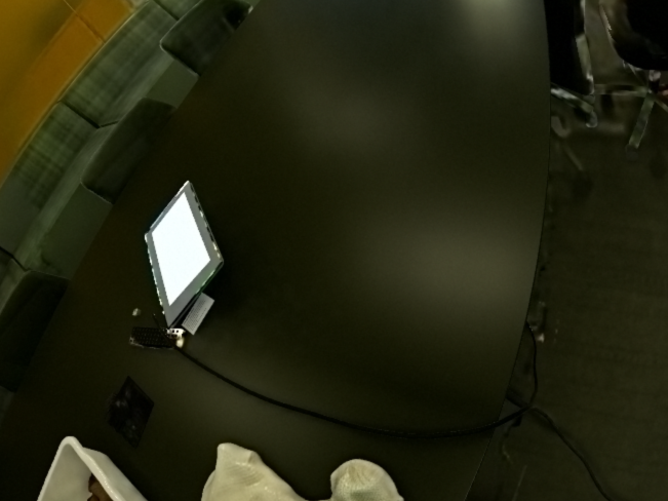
which nearer the chair near (636, 36) or point (447, 305) ... point (447, 305)
depth offset point (247, 159) relative to the tablet near (183, 229) ... 0.143 m
depth reading for the black cable near (434, 434) ... 0.428 m
